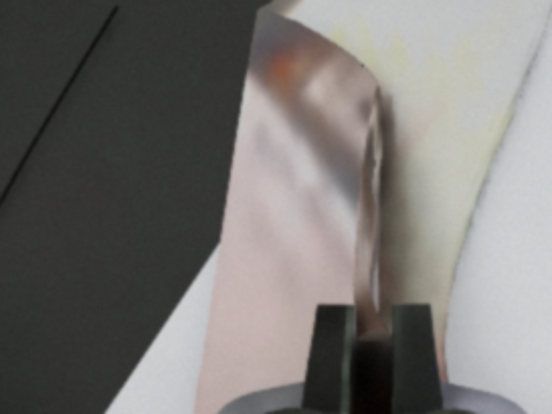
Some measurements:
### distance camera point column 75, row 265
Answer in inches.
Around 52.1 inches

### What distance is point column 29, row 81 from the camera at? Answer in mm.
Around 1678 millimeters

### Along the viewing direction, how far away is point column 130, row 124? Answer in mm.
Around 1450 millimeters

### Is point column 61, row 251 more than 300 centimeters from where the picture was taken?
No

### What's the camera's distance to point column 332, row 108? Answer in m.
Around 0.267 meters

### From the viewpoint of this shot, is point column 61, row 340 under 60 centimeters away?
No

